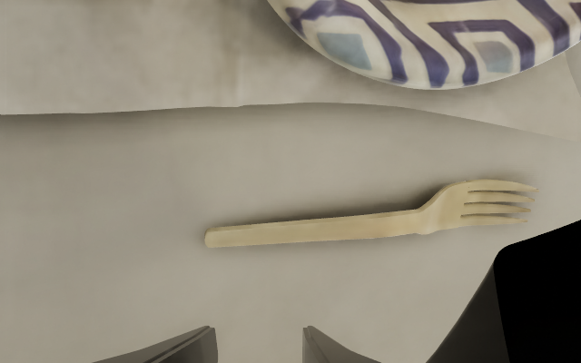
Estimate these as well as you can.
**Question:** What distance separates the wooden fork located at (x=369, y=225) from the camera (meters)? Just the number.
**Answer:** 0.189

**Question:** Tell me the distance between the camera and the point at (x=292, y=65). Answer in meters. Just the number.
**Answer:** 0.143

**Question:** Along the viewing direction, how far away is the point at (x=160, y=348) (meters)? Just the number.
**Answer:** 0.078

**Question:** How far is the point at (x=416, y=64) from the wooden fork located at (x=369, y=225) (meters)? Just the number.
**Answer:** 0.079

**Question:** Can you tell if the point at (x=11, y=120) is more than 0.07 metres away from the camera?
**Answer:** Yep

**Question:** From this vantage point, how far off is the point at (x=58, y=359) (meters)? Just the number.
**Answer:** 0.187

